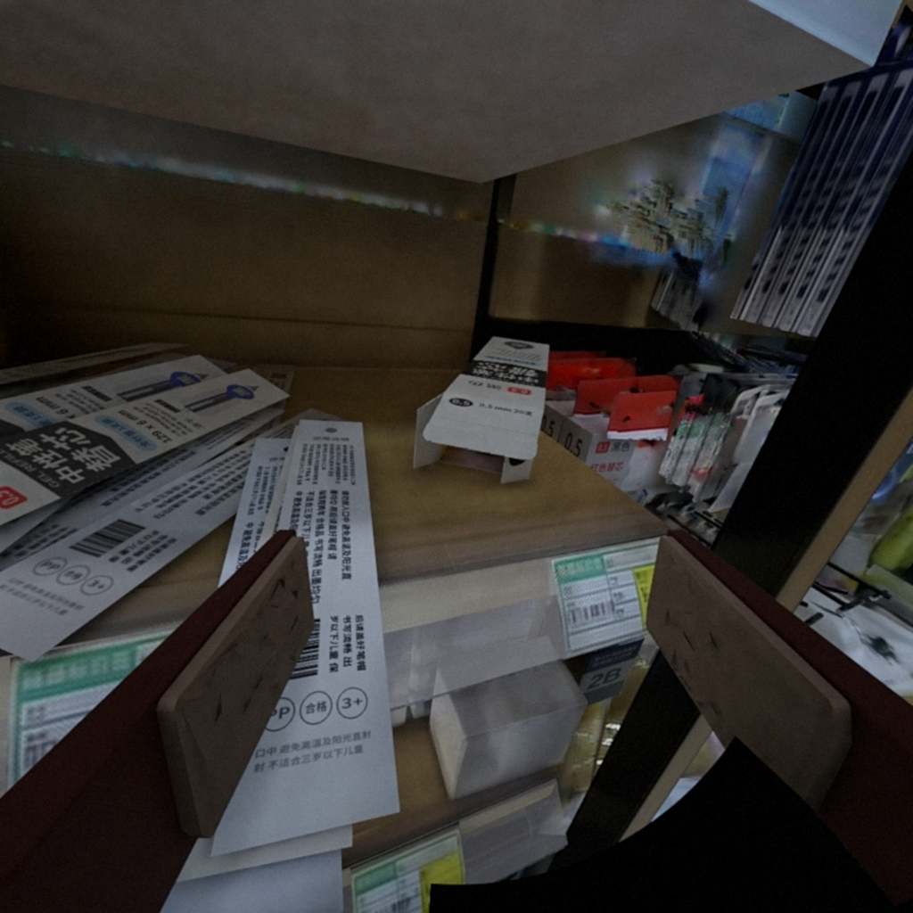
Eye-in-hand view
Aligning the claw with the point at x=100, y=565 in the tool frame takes 121 millimetres left and 22 millimetres down.
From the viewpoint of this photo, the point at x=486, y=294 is 405 millimetres away.
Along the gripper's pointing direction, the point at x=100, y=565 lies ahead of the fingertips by 41 millimetres.
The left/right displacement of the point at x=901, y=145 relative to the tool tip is 315 millimetres right.
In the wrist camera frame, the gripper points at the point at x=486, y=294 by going up.
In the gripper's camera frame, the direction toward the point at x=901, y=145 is up.
